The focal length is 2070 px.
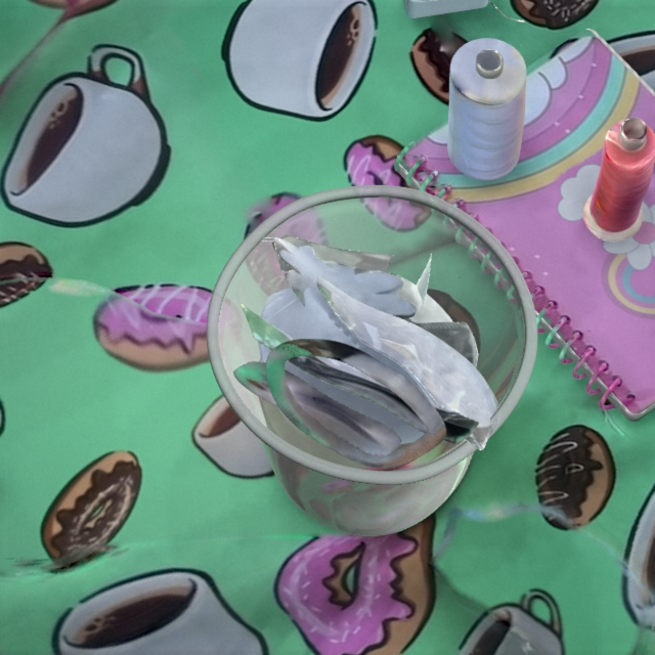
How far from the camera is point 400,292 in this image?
0.742 metres

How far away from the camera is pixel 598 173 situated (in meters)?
0.839

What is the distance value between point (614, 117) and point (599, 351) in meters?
0.108

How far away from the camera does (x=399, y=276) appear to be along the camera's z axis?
2.451 ft

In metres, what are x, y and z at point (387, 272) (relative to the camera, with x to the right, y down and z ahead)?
(0.021, -0.019, 0.733)

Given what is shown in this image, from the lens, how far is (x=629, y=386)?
796 millimetres

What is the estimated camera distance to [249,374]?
67.5cm

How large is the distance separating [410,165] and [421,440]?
0.207 m

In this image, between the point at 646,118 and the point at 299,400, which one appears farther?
the point at 646,118

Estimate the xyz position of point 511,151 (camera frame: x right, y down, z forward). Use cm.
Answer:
(7.2, -6.9, 81.7)

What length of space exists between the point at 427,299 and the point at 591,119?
15.0cm

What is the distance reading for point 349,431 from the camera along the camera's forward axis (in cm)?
66.7

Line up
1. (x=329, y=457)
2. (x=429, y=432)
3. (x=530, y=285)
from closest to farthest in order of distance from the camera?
1. (x=429, y=432)
2. (x=329, y=457)
3. (x=530, y=285)

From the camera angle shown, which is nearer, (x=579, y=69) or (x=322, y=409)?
(x=322, y=409)

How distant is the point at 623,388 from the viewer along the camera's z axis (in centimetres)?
79.6

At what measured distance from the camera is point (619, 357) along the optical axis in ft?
2.630

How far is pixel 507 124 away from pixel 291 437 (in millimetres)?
157
